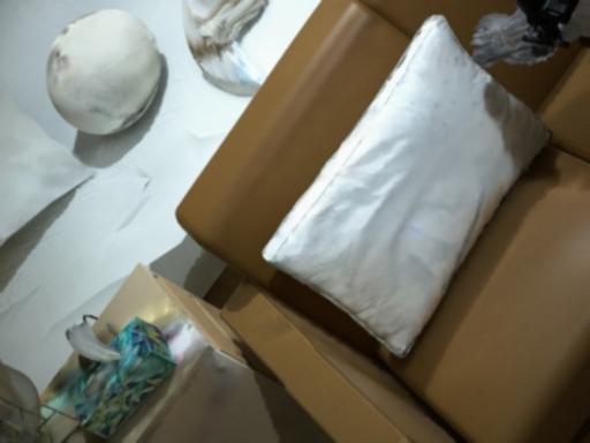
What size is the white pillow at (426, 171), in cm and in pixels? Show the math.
Physical size ≈ 53.4 cm
Opposite edges: (333, 303), (493, 78)
Apparent size = √((493 − 333)² + (303 − 78)²) = 276 px
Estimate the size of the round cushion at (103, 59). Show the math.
Physical size ≈ 30.9 cm
Opposite edges: (103, 9), (103, 133)
Apparent size = 133 − 9 = 124 px
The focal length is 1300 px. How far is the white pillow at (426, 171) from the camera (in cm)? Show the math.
Depth = focal length × physical size / apparent size = 1300 × 53.4 / 276 = 251.5 cm
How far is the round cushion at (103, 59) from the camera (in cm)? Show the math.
Depth = focal length × physical size / apparent size = 1300 × 30.9 / 124 = 324.0 cm
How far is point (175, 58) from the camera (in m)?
3.306
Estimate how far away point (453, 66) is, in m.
2.462
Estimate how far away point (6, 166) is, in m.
3.439
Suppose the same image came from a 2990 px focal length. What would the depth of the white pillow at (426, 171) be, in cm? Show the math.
Depth = focal length × physical size / apparent size = 2990 × 53.4 / 276 = 578.5 cm
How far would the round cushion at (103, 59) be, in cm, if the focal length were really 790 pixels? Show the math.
Depth = focal length × physical size / apparent size = 790 × 30.9 / 124 = 196.9 cm
